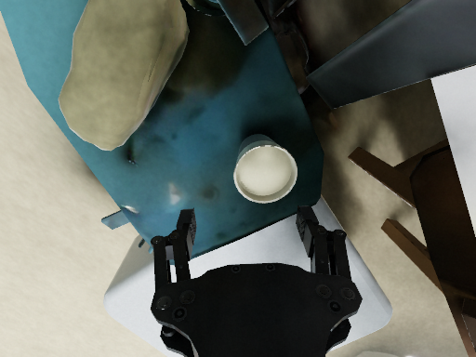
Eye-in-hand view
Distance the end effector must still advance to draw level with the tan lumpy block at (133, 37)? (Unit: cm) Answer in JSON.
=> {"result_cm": 8.5}
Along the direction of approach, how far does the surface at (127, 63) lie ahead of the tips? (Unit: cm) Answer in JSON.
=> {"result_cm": 8.2}
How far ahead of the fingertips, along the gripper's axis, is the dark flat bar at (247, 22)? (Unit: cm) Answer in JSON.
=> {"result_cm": 12.4}
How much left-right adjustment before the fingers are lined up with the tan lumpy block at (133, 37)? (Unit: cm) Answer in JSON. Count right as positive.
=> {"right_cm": -8.3}
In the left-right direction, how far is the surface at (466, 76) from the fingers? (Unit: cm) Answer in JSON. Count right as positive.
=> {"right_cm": 12.5}
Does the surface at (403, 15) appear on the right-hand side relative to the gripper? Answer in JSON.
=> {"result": true}
